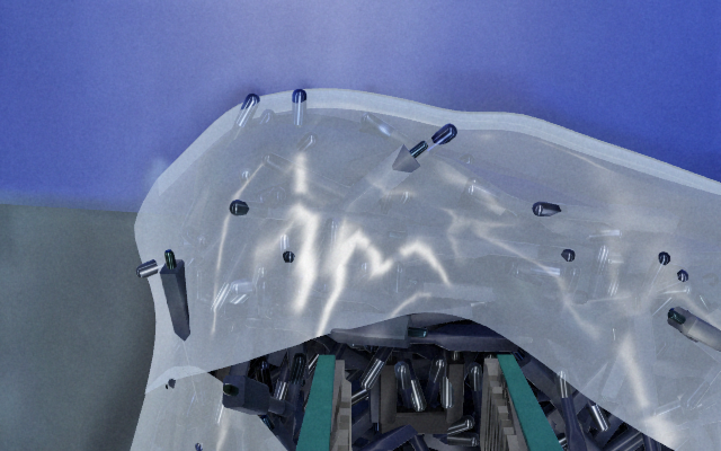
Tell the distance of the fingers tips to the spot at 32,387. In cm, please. Approximately 13.4cm
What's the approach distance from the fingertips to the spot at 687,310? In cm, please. Approximately 1.1cm
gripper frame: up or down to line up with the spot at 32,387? Down
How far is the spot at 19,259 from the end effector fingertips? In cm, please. Approximately 12.8cm
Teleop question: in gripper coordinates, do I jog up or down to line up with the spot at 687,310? Up
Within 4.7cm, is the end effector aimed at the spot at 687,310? No
